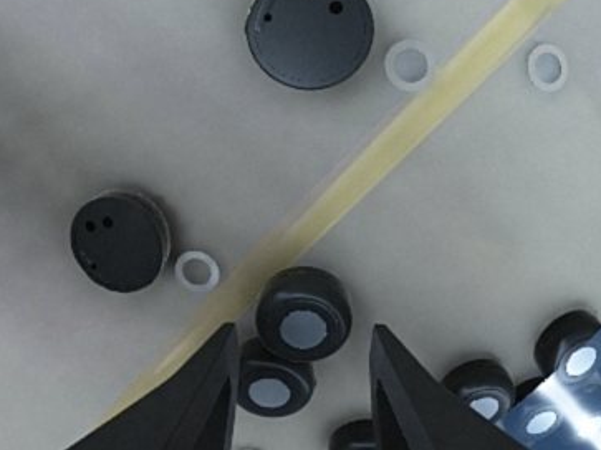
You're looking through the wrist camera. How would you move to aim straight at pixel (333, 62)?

7 millimetres right; 70 millimetres up

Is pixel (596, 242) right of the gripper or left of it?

Right

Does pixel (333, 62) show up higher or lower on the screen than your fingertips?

Higher

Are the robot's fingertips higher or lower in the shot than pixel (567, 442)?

Higher

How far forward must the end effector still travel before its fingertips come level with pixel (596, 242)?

22 millimetres

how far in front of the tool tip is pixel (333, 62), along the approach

17 millimetres

